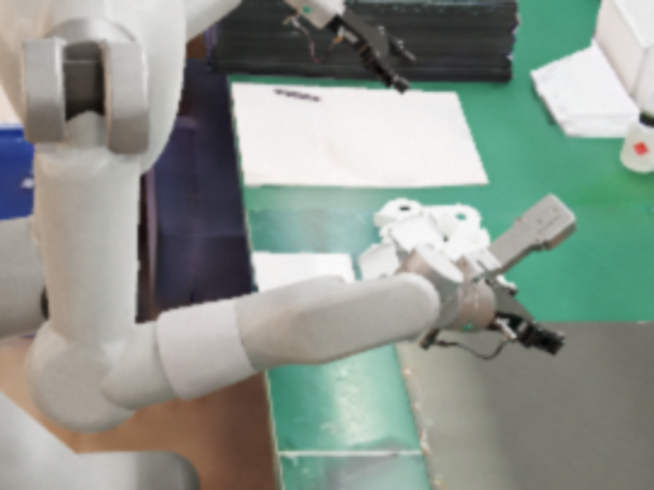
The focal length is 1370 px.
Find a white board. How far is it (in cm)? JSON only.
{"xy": [389, 138], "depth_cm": 217.7}
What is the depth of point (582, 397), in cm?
171.8
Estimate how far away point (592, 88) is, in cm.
232.7
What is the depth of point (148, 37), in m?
1.38
